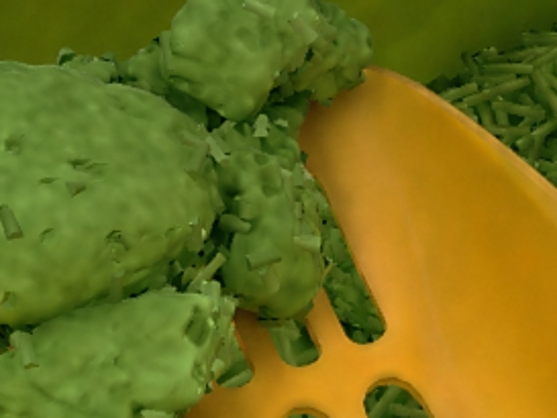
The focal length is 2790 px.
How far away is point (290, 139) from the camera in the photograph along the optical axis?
1.014 ft

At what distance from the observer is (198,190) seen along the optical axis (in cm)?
29.6

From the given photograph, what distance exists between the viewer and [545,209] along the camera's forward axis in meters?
0.302

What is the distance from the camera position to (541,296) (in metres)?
0.306

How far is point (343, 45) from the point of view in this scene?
31.9 centimetres

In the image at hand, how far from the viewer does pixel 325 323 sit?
315 mm

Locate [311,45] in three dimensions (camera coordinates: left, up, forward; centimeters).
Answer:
(-0.4, 1.8, 31.4)

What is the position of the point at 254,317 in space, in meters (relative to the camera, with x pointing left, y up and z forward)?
(0.003, -0.012, 0.312)

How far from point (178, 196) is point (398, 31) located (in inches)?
6.31

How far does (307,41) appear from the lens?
0.308 meters

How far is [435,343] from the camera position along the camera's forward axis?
316mm

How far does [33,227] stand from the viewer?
285mm

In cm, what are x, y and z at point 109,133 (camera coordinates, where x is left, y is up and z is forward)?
(1.8, 0.8, 29.4)
